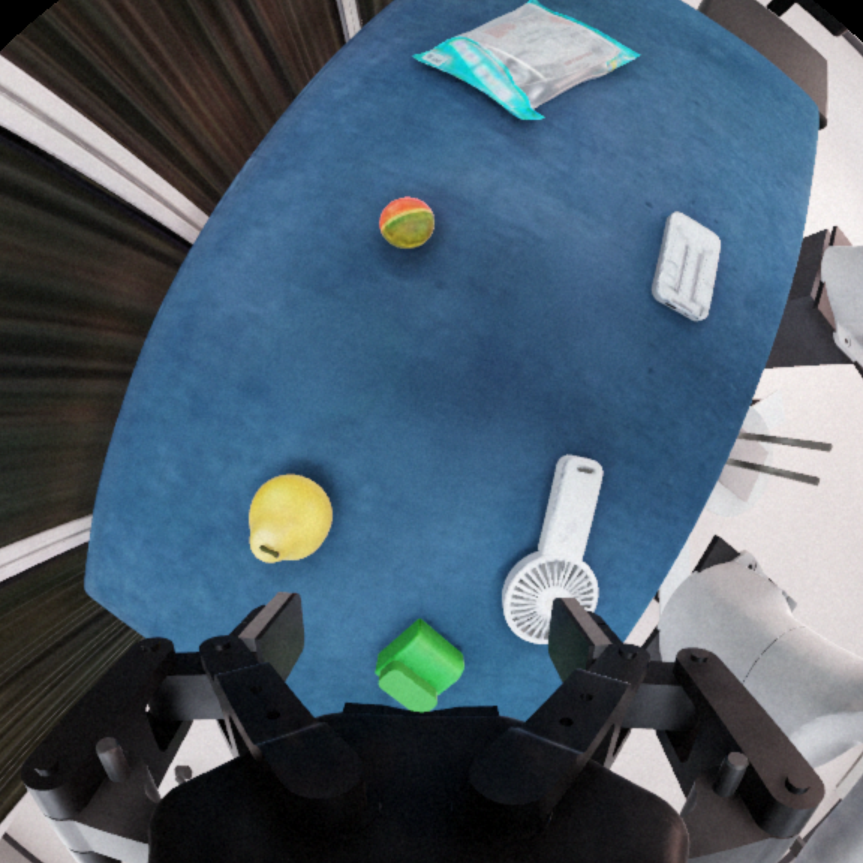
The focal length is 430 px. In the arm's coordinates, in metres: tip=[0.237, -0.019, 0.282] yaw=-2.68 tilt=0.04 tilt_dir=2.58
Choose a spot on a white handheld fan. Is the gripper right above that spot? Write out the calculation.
White handheld fan: pixel (547, 579)
Going straight down, the gripper lands at: (425, 490)
Gap right in the image ≈ 0.116 m
Gap up in the image ≈ -0.080 m
Image right, in the arm's axes = (cos(yaw), sin(yaw)) = (cos(-2.68), sin(-2.68)) = (-0.895, -0.445)
Image up, in the arm's axes = (-sin(yaw), cos(yaw)) = (0.445, -0.895)
Move = gap right * image right + gap up * image up = 0.116 * (-0.895, -0.445) + (-0.080) * (0.445, -0.895) = (-0.139, 0.020) m
Target = tip + move = (0.237, -0.019) + (-0.139, 0.020) = (0.098, 0.001) m
Distance to move = sqrt((-0.139)^2 + 0.020^2) = 0.140 m
Lined up (within 0.02 m)? 0.140 >= 0.02, so no
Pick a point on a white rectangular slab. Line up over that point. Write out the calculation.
White rectangular slab: pixel (695, 247)
Going straight down, the gripper lands at: (425, 490)
Gap right in the image ≈ 0.269 m
Gap up in the image ≈ 0.260 m
Image right, in the arm's axes = (cos(yaw), sin(yaw)) = (cos(-2.68), sin(-2.68)) = (-0.895, -0.445)
Image up, in the arm's axes = (-sin(yaw), cos(yaw)) = (0.445, -0.895)
Move = gap right * image right + gap up * image up = 0.269 * (-0.895, -0.445) + 0.260 * (0.445, -0.895) = (-0.125, -0.352) m
Target = tip + move = (0.237, -0.019) + (-0.125, -0.352) = (0.112, -0.371) m
Distance to move = sqrt((-0.125)^2 + (-0.352)^2) = 0.374 m
Lined up already (within 0.02 m)? 0.374 >= 0.02, so no
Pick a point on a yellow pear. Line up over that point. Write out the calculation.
Yellow pear: pixel (283, 504)
Going straight down, the gripper lands at: (425, 490)
Gap right in the image ≈ -0.112 m
Gap up in the image ≈ 0.000 m
Image right, in the arm's axes = (cos(yaw), sin(yaw)) = (cos(-2.68), sin(-2.68)) = (-0.895, -0.445)
Image up, in the arm's axes = (-sin(yaw), cos(yaw)) = (0.445, -0.895)
Move = gap right * image right + gap up * image up = -0.112 * (-0.895, -0.445) + 0.000 * (0.445, -0.895) = (0.100, 0.050) m
Target = tip + move = (0.237, -0.019) + (0.100, 0.050) = (0.337, 0.031) m
Distance to move = sqrt(0.100^2 + 0.050^2) = 0.112 m
Lined up already (within 0.02 m)? 0.112 >= 0.02, so no
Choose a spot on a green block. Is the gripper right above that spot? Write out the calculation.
Green block: pixel (412, 685)
Going straight down, the gripper lands at: (425, 490)
Gap right in the image ≈ -0.010 m
Gap up in the image ≈ -0.174 m
Image right, in the arm's axes = (cos(yaw), sin(yaw)) = (cos(-2.68), sin(-2.68)) = (-0.895, -0.445)
Image up, in the arm's axes = (-sin(yaw), cos(yaw)) = (0.445, -0.895)
Move = gap right * image right + gap up * image up = -0.010 * (-0.895, -0.445) + (-0.174) * (0.445, -0.895) = (-0.068, 0.160) m
Target = tip + move = (0.237, -0.019) + (-0.068, 0.160) = (0.169, 0.141) m
Distance to move = sqrt((-0.068)^2 + 0.160^2) = 0.174 m
Lined up (within 0.02 m)? 0.174 >= 0.02, so no
